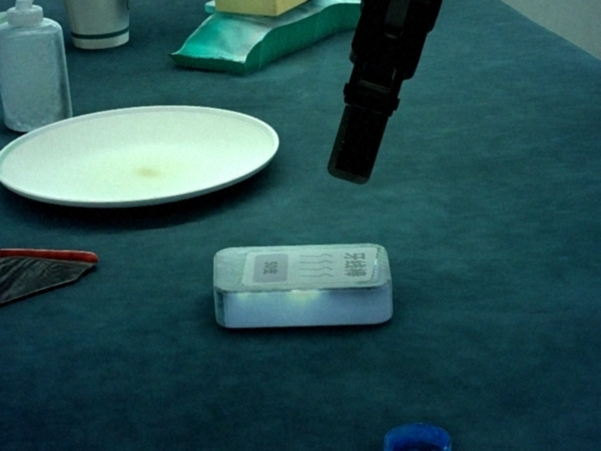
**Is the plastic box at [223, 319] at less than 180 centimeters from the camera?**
Yes.

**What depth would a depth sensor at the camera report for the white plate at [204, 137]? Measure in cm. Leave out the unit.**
104.4

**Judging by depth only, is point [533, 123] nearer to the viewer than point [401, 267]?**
No.

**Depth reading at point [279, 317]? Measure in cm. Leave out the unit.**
75.6

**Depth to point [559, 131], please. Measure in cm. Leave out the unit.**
103.4

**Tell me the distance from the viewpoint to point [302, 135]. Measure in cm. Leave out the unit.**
105.9

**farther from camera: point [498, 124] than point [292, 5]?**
No.

